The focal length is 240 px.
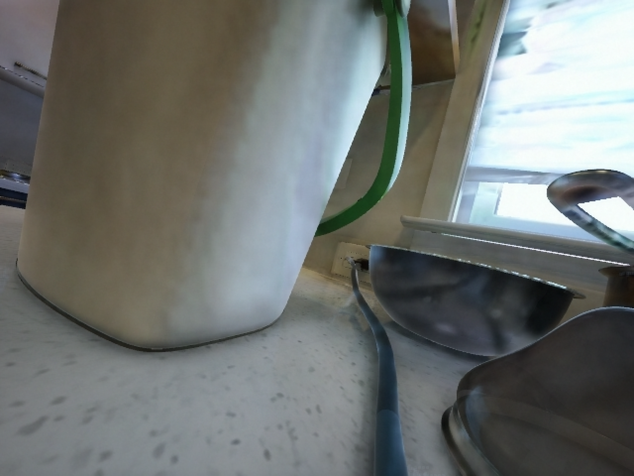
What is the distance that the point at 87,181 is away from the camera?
100 mm

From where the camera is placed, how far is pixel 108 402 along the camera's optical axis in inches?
2.65

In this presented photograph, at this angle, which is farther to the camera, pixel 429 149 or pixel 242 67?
pixel 429 149

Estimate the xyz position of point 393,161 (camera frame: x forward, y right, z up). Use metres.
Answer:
(0.155, 0.050, 0.050)

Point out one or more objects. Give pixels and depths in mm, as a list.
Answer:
- power cord (391, 465): 59 mm
- white bin (242, 139): 93 mm
- steel bowl (490, 309): 180 mm

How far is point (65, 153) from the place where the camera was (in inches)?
4.22

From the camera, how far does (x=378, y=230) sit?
21.86 inches

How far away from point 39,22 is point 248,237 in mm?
2013

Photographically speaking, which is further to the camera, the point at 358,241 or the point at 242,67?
the point at 358,241

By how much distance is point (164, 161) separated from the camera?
0.089 meters

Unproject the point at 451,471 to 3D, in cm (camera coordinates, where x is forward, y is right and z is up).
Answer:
(7.6, 4.3, -7.4)

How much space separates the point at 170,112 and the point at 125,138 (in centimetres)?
2.3

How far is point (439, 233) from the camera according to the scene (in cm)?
48.5

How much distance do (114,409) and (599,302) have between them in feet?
1.755

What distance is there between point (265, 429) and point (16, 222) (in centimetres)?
36.0

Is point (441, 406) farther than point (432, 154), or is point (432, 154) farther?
point (432, 154)

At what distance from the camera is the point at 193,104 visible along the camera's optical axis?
8.8 centimetres

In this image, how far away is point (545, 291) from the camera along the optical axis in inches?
6.92
